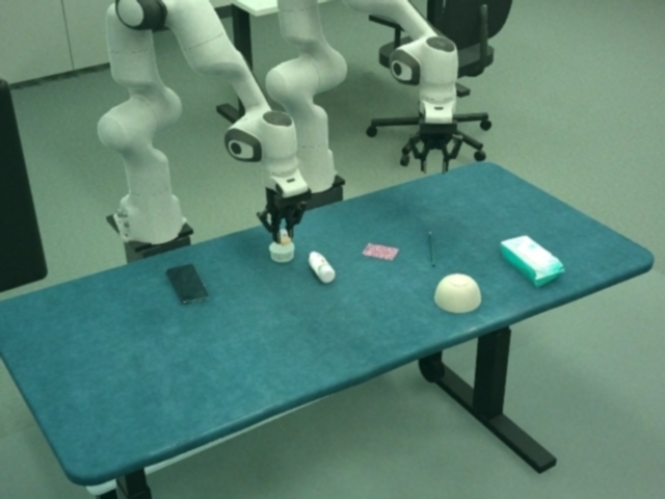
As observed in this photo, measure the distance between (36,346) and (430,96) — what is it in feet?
3.587

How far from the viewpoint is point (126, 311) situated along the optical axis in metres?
2.280

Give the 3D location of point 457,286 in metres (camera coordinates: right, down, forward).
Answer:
(0.298, 0.088, 2.251)

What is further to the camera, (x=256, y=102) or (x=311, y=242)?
(x=311, y=242)

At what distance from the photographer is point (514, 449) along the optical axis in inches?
113.54

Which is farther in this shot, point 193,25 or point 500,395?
point 500,395

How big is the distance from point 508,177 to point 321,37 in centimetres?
71.3

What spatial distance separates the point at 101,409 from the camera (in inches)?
78.07

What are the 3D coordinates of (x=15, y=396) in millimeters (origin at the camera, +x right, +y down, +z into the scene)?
(-1058, 490, 3152)

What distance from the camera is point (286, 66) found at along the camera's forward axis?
8.416 feet

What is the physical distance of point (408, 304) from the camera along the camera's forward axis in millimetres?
2288

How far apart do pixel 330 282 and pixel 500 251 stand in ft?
1.526

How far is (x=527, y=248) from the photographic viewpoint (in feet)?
7.892

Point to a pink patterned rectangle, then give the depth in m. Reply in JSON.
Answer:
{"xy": [370, 251], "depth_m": 2.490}

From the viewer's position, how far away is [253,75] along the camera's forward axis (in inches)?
91.33

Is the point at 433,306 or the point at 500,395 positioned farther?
the point at 500,395

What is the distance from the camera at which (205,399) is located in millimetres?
2003

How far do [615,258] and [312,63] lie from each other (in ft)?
3.154

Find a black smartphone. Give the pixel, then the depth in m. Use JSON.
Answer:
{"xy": [189, 281], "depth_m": 2.370}
